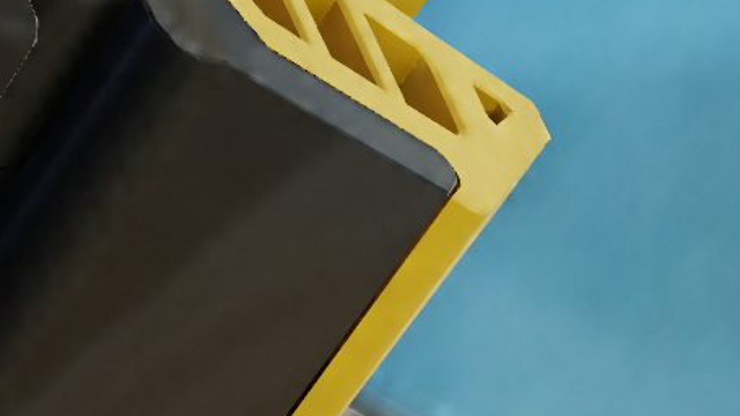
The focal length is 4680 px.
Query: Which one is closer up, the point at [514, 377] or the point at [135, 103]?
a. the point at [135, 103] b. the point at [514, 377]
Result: a
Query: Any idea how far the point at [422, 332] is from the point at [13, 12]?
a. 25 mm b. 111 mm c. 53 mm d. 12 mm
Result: b
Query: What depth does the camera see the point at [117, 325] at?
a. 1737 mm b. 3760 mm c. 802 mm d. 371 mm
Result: d
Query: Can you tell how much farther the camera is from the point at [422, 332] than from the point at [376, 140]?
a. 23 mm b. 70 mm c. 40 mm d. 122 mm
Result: b
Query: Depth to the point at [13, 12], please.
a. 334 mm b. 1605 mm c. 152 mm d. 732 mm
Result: a
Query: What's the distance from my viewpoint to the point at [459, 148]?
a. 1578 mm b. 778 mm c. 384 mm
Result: c
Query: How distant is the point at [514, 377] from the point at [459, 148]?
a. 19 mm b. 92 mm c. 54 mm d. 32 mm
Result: c
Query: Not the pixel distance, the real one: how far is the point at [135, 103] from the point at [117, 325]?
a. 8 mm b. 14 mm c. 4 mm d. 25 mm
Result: d
